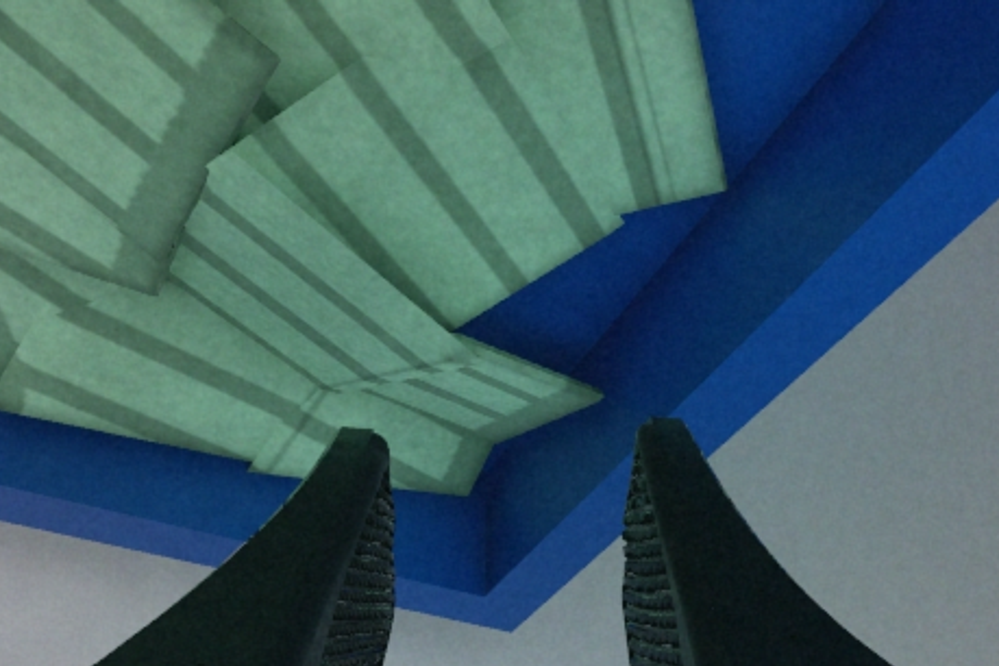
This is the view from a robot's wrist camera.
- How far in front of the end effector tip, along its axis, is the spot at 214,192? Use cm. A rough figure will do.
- 14 cm
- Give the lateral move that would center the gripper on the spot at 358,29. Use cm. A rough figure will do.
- left: 4 cm
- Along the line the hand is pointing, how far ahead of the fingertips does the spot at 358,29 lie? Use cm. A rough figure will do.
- 14 cm
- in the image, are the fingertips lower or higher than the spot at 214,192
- lower
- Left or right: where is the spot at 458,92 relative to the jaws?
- left
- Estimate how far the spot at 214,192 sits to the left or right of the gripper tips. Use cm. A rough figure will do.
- left: 8 cm
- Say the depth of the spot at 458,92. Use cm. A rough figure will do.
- 25 cm
